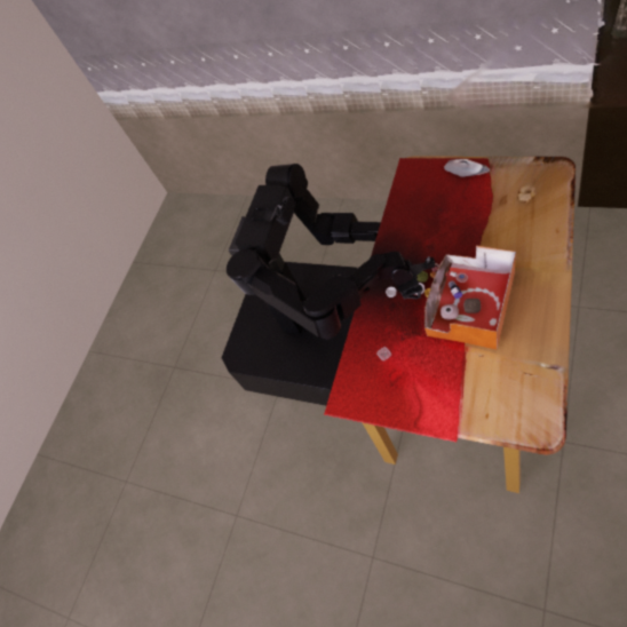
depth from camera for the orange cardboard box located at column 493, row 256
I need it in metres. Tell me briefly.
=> About 1.95 metres.
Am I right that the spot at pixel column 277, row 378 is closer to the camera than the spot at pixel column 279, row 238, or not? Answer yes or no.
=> No
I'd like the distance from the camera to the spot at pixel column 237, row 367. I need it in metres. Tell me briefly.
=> Approximately 2.67 metres.
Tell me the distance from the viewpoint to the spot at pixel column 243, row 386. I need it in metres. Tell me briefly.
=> 2.80 metres.
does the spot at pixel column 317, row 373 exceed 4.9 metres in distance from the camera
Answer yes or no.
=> No
